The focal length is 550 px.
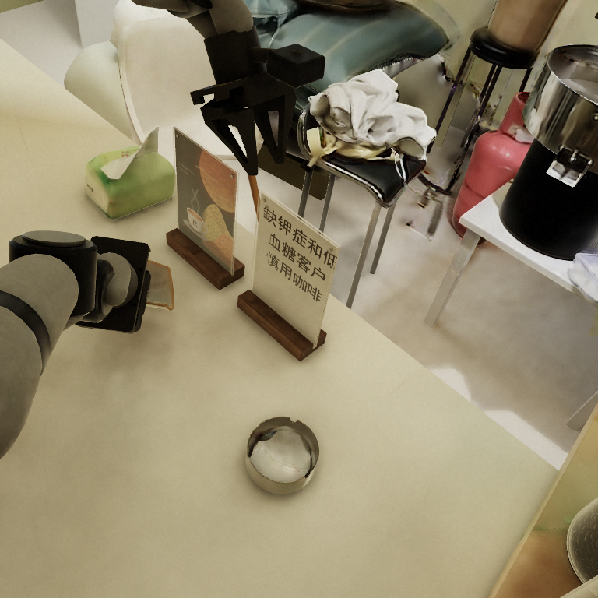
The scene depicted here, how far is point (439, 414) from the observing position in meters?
0.707

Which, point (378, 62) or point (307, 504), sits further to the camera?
point (378, 62)

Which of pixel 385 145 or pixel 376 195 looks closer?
pixel 376 195

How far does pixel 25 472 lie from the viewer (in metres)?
0.589

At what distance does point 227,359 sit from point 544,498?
1.376 feet

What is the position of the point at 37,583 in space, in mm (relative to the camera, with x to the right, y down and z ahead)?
(-248, 271, 519)

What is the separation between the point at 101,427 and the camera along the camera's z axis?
635mm

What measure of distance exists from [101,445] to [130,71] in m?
1.489

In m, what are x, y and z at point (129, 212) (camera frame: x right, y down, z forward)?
(-0.275, -0.140, 0.885)

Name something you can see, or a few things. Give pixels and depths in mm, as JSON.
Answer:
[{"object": "poster", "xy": [205, 223], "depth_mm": 785}, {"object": "round steel ashtray", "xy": [273, 460], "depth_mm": 625}, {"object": "white paper sign", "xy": [307, 260], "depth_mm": 653}, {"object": "green tissue box", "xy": [129, 175], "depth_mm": 848}]

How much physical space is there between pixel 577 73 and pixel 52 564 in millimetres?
1800

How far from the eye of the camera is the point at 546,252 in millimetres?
1665

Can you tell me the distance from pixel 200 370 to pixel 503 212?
1357 mm

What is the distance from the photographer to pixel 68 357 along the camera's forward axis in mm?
693

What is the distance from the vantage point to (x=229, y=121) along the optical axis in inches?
22.46

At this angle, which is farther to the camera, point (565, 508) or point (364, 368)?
point (364, 368)

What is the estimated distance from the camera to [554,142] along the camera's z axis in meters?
1.417

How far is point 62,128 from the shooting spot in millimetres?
1034
